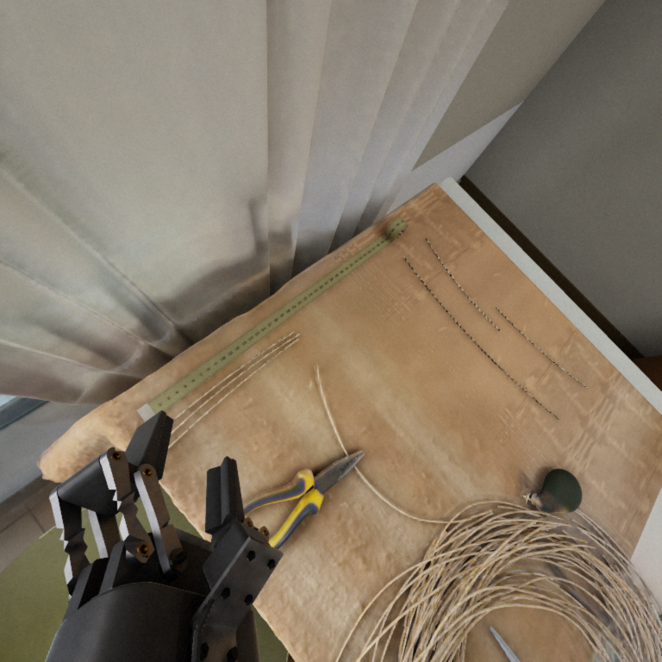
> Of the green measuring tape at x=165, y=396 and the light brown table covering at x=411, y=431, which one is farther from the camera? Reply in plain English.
The light brown table covering is deeper.
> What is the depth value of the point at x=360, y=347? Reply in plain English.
About 36.6 cm.
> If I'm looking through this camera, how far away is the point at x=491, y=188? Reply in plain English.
Its depth is about 138.1 cm.
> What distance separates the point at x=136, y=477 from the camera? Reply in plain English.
Around 14.5 cm.
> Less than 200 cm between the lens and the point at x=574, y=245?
yes
